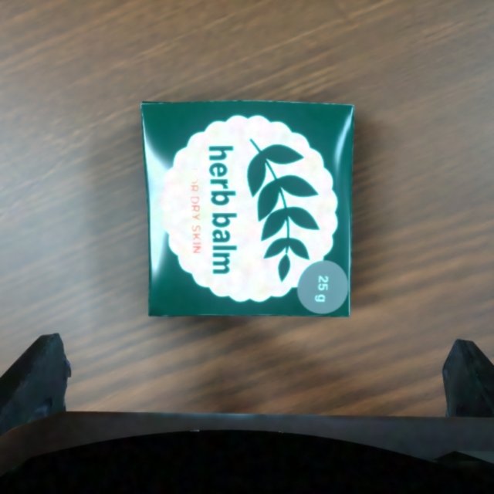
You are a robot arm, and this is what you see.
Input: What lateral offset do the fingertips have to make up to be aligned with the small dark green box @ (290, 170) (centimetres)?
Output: 1.2 centimetres to the right
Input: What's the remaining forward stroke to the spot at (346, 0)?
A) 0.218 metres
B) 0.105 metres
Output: B) 0.105 metres
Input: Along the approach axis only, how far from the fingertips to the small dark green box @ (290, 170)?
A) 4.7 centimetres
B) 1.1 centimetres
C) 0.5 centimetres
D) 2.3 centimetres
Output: A) 4.7 centimetres
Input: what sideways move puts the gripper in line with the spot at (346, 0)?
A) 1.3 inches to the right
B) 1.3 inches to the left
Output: A) 1.3 inches to the right
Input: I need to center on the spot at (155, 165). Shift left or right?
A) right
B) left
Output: B) left
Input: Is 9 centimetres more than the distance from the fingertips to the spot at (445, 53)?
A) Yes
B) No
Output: B) No
